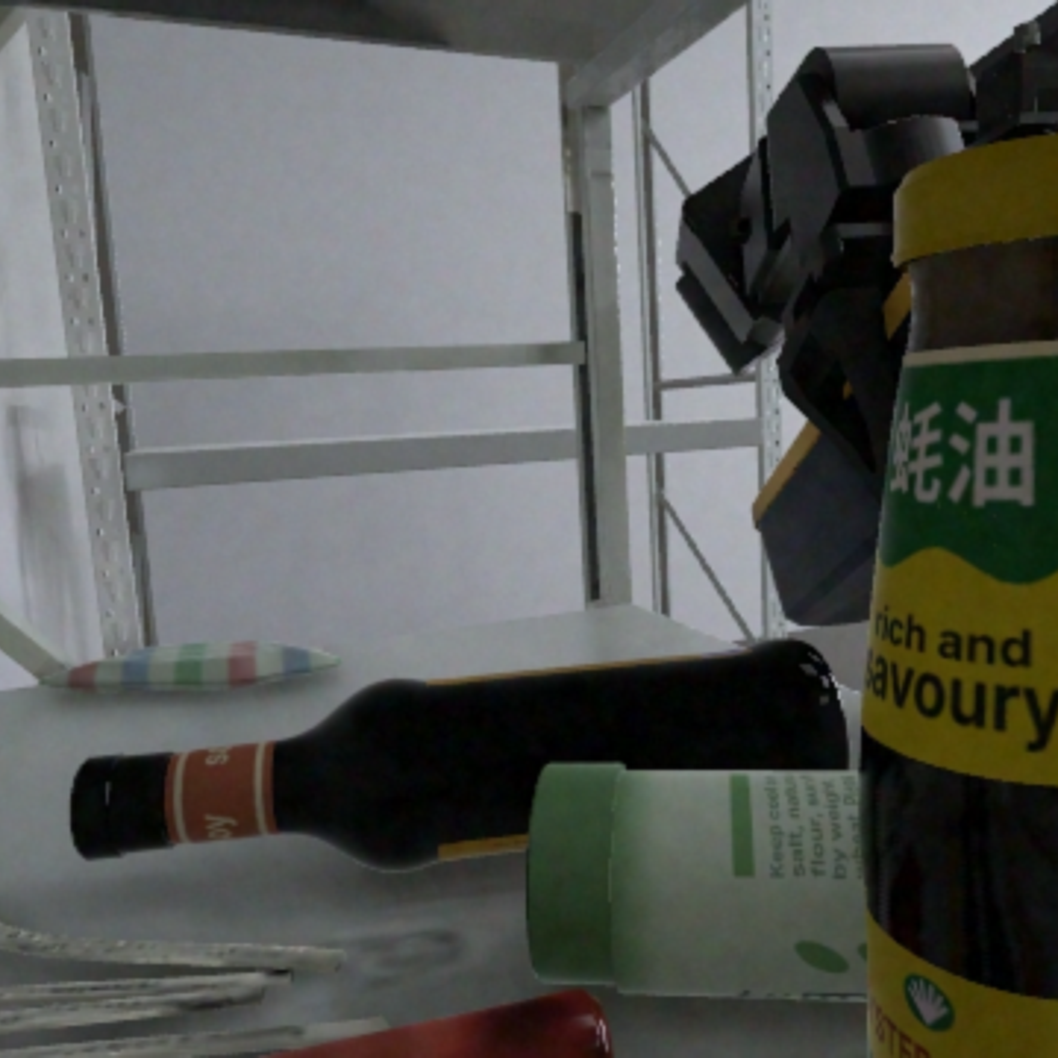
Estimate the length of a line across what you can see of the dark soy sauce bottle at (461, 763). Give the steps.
Actual size ≈ 24.5 cm
Edge pixels: (70, 834), (840, 695)
Size in pixels = sqrt((840 - 70)^2 + (834 - 695)^2) = 782 px
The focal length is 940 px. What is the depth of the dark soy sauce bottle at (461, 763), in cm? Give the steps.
Distance from the camera = focal length * actual size / size in pixels = 940 * 24.5 / 782 = 29.5 cm
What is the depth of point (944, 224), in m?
0.134
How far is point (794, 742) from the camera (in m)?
0.308
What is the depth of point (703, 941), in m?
0.220
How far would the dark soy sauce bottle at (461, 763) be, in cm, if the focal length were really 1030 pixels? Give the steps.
Distance from the camera = focal length * actual size / size in pixels = 1030 * 24.5 / 782 = 32.3 cm
